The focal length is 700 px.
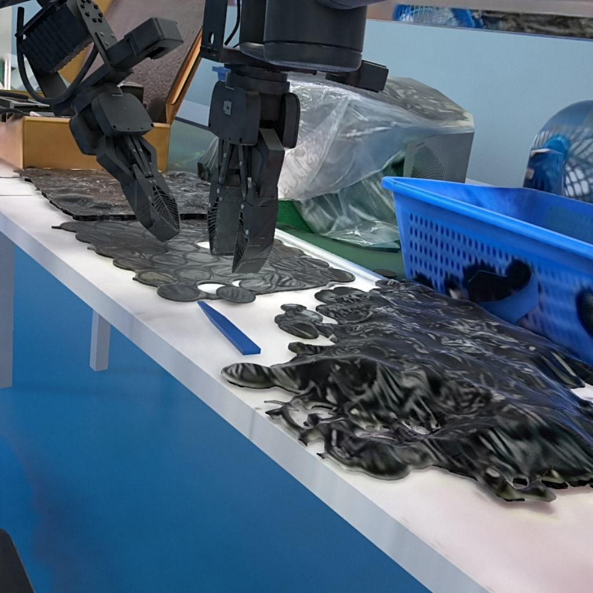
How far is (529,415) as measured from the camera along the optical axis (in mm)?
478

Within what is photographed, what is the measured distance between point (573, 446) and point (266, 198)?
12.44 inches

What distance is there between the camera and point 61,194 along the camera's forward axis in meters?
0.940

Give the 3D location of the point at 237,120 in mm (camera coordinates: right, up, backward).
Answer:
(-50, 149, -594)

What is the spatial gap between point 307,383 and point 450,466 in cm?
12.3

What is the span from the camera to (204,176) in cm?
115.1

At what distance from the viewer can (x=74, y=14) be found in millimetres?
749

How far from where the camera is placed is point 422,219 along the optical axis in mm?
785

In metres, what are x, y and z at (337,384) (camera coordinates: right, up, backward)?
(0.030, -0.064, -0.507)

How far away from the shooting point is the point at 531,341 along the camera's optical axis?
2.098ft

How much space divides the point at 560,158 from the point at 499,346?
20.43 inches

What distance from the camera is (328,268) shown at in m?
0.813

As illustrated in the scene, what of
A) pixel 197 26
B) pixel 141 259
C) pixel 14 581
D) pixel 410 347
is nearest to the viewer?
pixel 410 347

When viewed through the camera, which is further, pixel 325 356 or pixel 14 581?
pixel 14 581

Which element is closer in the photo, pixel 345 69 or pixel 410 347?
pixel 345 69

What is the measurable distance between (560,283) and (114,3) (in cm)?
113.0

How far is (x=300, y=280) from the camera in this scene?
75.8 cm

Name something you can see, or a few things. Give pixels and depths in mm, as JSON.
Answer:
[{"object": "dark grey disc", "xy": [237, 297], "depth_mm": 675}, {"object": "dark grey sheet", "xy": [136, 255], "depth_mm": 756}]
